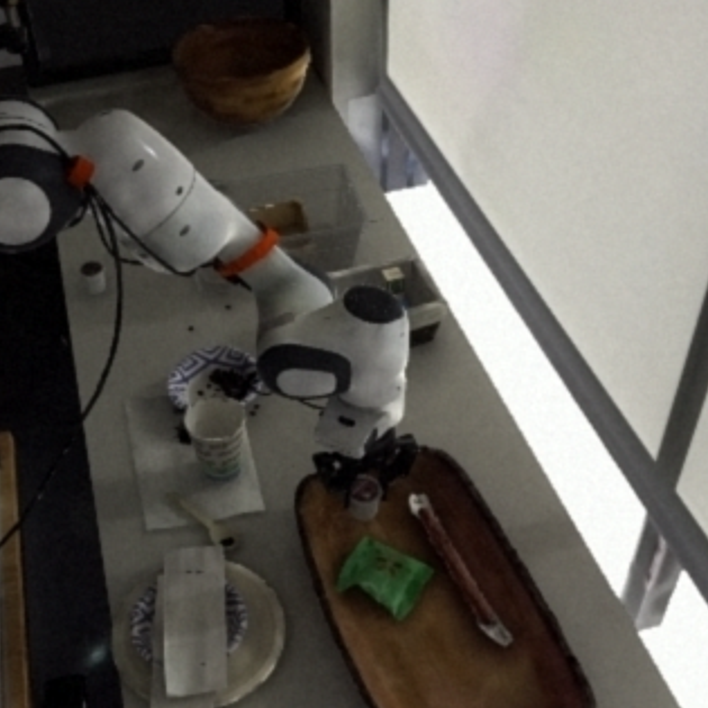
Is the green packet at <401, 587> nearer the camera than the wooden bowl at <255, 79> is? Yes or no? Yes.
The coffee cup at <225, 455> — depth? 1.5m.
distance from camera to the white folded napkin at <185, 652>? 1.3m.
Estimate the depth separation of the spot at pixel <138, 468> relative to the spot at pixel <122, 151>. 0.5m.
Which one's further back, the brown wooden tray at <515, 700> or the spot at pixel <79, 374>? The spot at pixel <79, 374>.
From the camera's point of view, how much farther is the spot at pixel <477, 448> than the spot at pixel <259, 345>? 0.4m.
What's the camera's distance to the spot at pixel <210, 174>? 2.1m.
